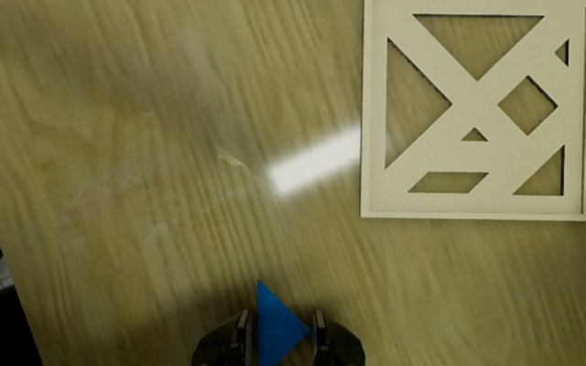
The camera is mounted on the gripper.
Q1. If you measured straight from the small blue triangle @ <282, 333> to the tangram board @ <529, 54> with a ruler, what would you get?
A1. Around 214 mm, point to point.

Q2. If you stretched a string from the spot at pixel <304, 356> straight to the spot at pixel <368, 277>, how long would it be?
A2. Best guess: 60 mm.

Q3. camera to the tangram board @ <529, 54> distance pls
A3. 177 mm.

Q4. Estimate how far from the lens the small blue triangle @ <282, 333> is.
A4. Roughly 179 mm.

